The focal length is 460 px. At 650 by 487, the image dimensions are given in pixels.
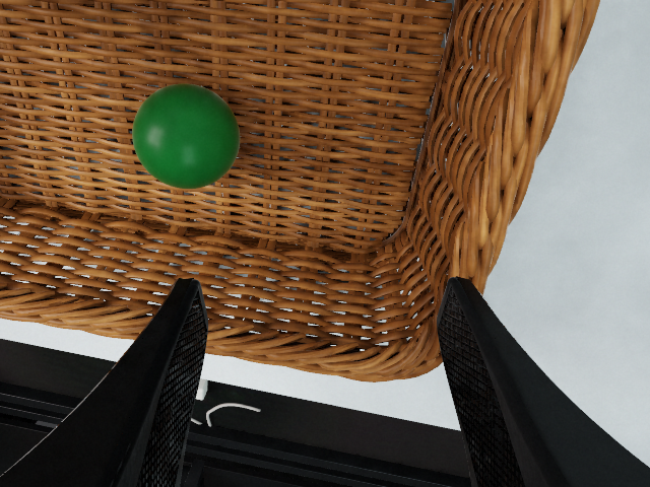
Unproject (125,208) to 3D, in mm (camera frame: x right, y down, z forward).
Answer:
(-107, -19, 245)

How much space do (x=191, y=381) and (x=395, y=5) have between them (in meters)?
0.151

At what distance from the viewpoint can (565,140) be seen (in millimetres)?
208

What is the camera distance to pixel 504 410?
9.3cm

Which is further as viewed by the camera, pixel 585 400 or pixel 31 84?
pixel 585 400

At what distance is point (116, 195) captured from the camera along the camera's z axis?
24.4 centimetres

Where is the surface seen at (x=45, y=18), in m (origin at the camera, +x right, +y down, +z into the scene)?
(-0.120, -0.097, 0.195)

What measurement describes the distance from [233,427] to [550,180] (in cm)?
29.8

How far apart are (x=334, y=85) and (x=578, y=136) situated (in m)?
0.109

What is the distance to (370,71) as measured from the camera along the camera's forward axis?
7.59 inches

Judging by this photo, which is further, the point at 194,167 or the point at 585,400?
the point at 585,400

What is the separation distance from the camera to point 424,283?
0.211 metres

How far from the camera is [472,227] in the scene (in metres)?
0.157

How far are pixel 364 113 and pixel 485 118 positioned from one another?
0.061m

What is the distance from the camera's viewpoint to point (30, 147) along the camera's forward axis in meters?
0.233

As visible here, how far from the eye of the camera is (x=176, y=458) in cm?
10.6

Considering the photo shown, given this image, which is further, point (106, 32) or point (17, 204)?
point (17, 204)

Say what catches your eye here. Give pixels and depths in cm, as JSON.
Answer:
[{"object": "green ball", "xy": [193, 122], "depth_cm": 17.2}, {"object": "brown wicker basket", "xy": [470, 208], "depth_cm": 15.7}]
